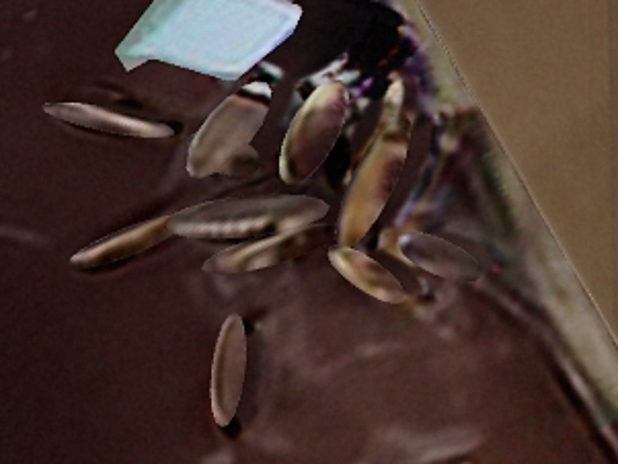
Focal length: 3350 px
the flat bluish-white sheet located at (233, 19) depth value: 0.622 m.
range the spot at (247, 89) to the spot at (284, 259): 0.034 m.
the spot at (284, 259) camera range: 0.606 m.
